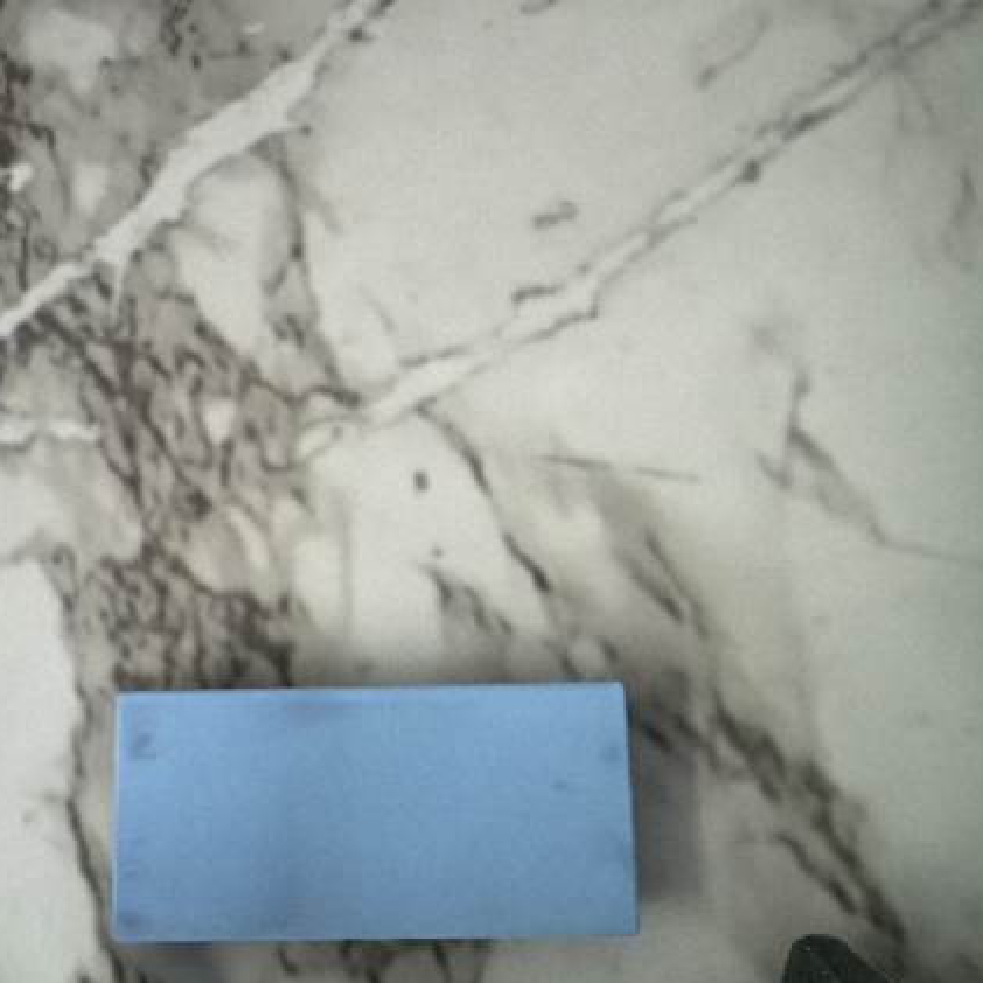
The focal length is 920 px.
> is the spot at [510, 251] on the gripper's right side
Answer yes or no.
yes
> The gripper should point straight at the light blue block at pixel [489, 841]. How far must it move in each in-plane direction? Use cm.
Approximately 1.2cm to the right and 0.8cm up.
> Which vertical adjustment, up or down in the camera picture, aims the jaws straight at the spot at [622, 617]?
Up, toward the spot at [622, 617].
> What left/right and up/down correction puts the spot at [148, 162] dead ahead of the jaws? Use cm.
Shift 3.4cm to the left and 7.2cm up.
> How far does the spot at [622, 617] sit to either side of the jaws? Use cm.
Maybe 3.2cm to the right.
